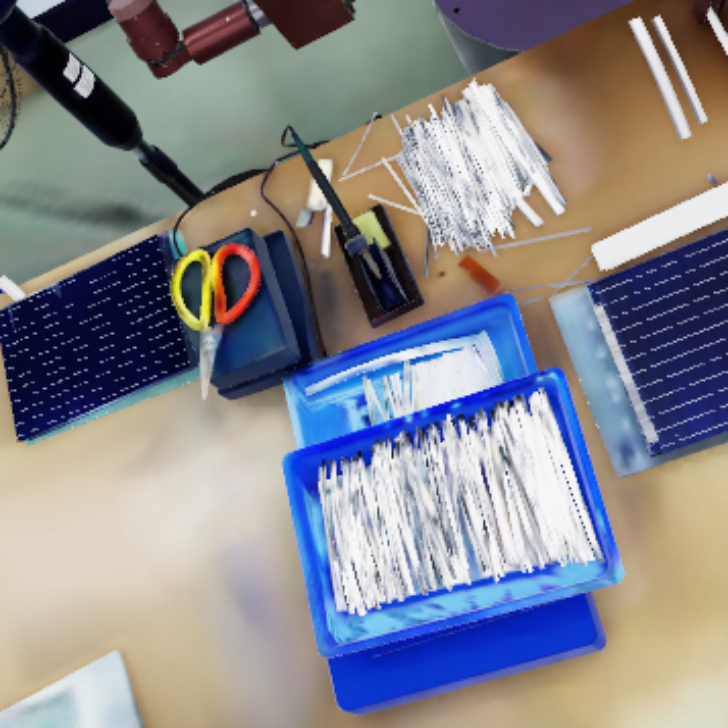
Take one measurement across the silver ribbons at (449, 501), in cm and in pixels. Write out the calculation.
True size ≈ 28.9 cm
Edges: (324, 529), (574, 474)
Size in pixels = sqrt((574 - 324)^2 + (529 - 474)^2) = 256 px
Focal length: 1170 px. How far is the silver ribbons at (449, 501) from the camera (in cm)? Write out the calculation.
Depth = focal length * true size / size in pixels = 1170 * 28.9 / 256 = 132.1 cm
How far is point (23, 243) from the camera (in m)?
2.721
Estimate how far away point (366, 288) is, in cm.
147.4
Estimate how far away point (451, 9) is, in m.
2.069
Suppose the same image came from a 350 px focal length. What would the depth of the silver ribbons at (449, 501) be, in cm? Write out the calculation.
Depth = focal length * true size / size in pixels = 350 * 28.9 / 256 = 39.5 cm
